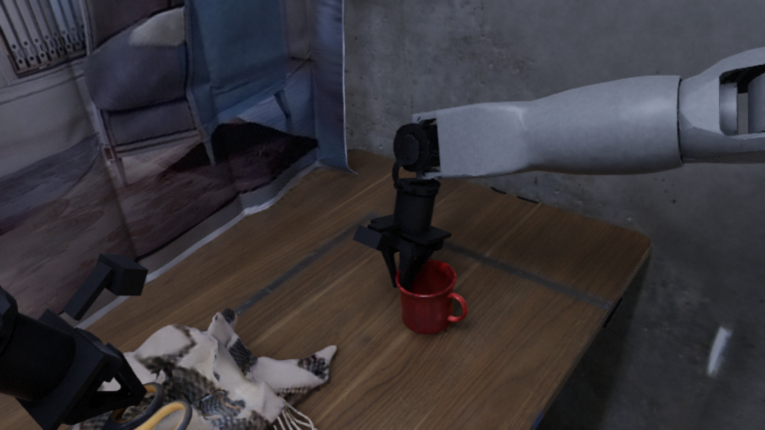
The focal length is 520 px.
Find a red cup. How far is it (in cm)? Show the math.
Location: (436, 276)
Edges: (400, 306), (454, 289)
Apparent span = √((454 − 400)² + (306 − 289)²) = 57 px
Physical span ≈ 8.3 cm
Distance = focal length × physical span ÷ apparent span = 520 × 8.3 ÷ 57 = 75.7 cm
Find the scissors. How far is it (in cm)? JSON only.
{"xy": [148, 418], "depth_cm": 46.5}
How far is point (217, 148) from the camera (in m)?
0.990
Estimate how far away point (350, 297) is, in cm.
86.1
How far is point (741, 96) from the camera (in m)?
0.756
